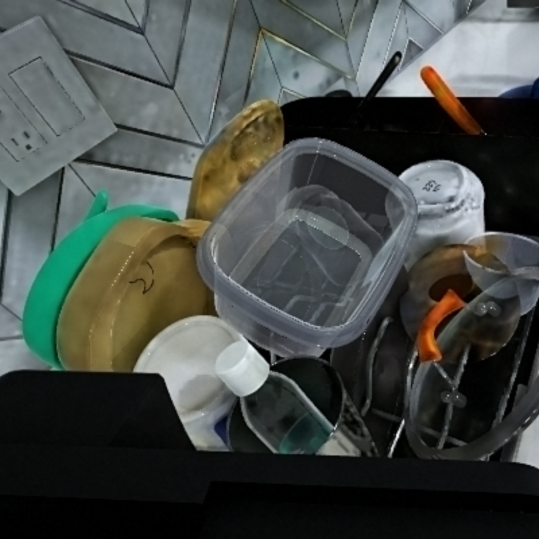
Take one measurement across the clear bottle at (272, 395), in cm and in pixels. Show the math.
Actual size ≈ 3.3 cm
Edge pixels: (246, 423), (290, 378)
Apparent size = √((290 − 246)² + (423 − 378)²) = 63 px
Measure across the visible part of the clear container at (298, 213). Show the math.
Actual size ≈ 15.3 cm
Edge pixels: (246, 338), (366, 158)
Apparent size = √((366 − 246)² + (338 − 158)²) = 216 px
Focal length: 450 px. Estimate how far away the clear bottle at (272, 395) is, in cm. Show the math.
Distance = focal length × actual size ÷ apparent size = 450 × 3.3 ÷ 63 = 23.6 cm
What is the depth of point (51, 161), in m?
0.47
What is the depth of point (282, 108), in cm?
48.6
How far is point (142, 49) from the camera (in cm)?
50.5
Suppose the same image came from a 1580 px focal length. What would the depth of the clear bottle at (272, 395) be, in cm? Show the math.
Distance = focal length × actual size ÷ apparent size = 1580 × 3.3 ÷ 63 = 82.8 cm
